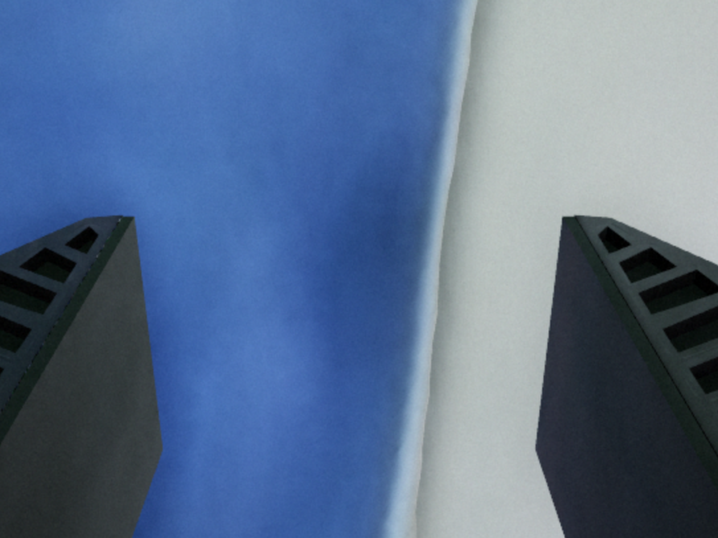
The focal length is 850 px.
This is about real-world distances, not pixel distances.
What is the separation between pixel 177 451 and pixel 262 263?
0.091ft

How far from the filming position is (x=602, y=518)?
0.067 m

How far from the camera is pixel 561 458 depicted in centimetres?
8.0

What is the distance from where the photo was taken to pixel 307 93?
10.7 cm

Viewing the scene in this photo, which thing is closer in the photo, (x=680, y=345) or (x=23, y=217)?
(x=680, y=345)

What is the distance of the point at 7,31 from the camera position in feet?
0.348

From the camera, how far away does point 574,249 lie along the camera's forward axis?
0.074 metres

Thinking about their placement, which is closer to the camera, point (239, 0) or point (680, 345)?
point (680, 345)

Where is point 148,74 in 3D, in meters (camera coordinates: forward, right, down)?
(0.104, -0.026, -0.024)

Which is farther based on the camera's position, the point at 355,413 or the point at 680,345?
the point at 355,413

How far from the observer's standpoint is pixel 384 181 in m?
0.112

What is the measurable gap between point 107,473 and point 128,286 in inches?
0.65

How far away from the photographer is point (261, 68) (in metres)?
0.105

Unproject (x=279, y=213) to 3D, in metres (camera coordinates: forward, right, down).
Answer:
(0.106, -0.010, -0.007)

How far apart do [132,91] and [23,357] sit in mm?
55

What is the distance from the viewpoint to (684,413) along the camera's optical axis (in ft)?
0.172

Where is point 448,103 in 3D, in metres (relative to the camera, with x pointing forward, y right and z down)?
(0.116, 0.012, -0.023)

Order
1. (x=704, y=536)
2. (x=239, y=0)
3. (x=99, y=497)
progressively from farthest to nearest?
(x=239, y=0) → (x=99, y=497) → (x=704, y=536)

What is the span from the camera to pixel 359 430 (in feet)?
0.388

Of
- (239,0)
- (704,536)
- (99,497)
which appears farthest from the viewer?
(239,0)

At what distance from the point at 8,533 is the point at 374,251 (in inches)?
2.69

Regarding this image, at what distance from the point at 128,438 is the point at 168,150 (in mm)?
41
